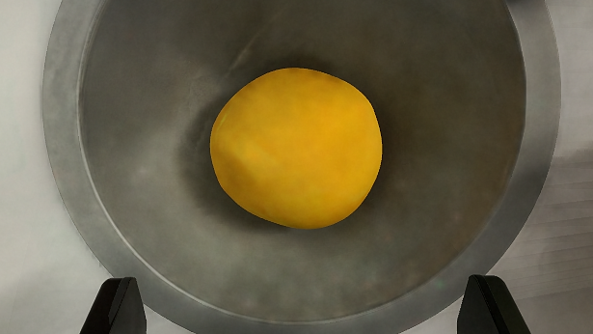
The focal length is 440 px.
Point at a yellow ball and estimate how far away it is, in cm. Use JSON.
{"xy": [301, 151], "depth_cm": 14.3}
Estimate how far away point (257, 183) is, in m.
0.148
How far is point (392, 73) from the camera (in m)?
0.185
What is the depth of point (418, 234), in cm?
16.5
